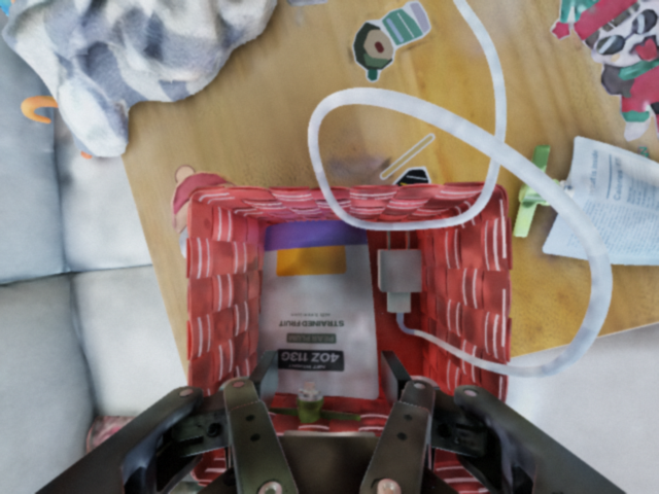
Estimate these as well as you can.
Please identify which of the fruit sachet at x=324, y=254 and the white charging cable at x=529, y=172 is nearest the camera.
The white charging cable.

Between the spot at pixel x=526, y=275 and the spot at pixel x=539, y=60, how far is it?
~15.4 centimeters.

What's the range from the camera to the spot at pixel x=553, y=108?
~17.6 centimeters.

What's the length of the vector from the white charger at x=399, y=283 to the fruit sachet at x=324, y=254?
~5.1 centimeters.

